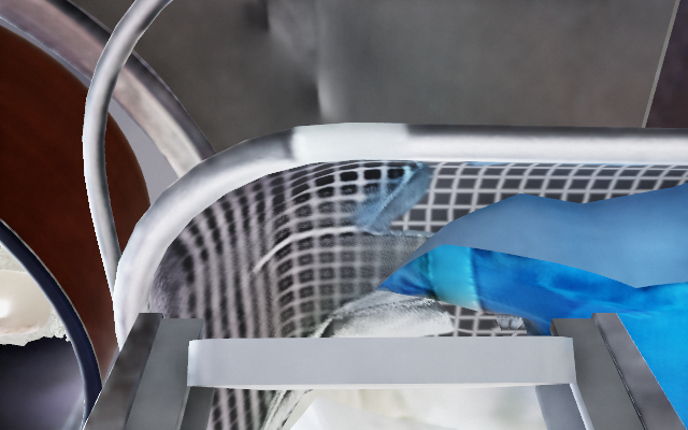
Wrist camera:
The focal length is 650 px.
Q: depth check: the point at (403, 141) beyond the point at (362, 72)? (Y/N)
A: N
Q: Is it the point at (52, 232) or the point at (362, 167) that's farther from the camera?
A: the point at (52, 232)
Q: In this picture, how far from the camera is the point at (180, 67), in centimetres?
A: 33.4 centimeters
Q: I'd like the distance from the camera to the point at (19, 384). Report lengths in centimetres.
A: 37.6 centimeters
Q: What's the depth of the point at (175, 63) in this frame, in centimetres?
A: 33.4 centimeters
